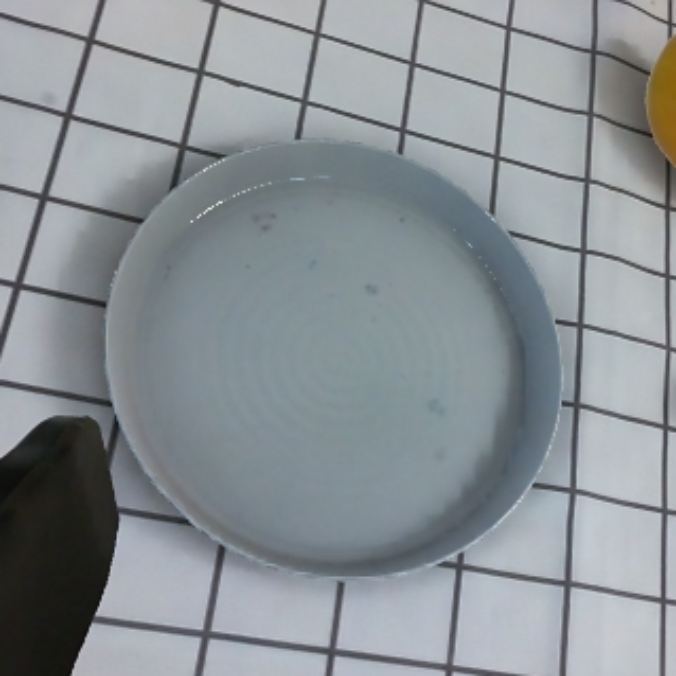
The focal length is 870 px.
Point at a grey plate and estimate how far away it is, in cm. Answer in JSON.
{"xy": [352, 285], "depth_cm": 37.3}
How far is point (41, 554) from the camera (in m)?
0.104
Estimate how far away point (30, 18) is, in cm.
37.1
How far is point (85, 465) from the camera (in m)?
0.116
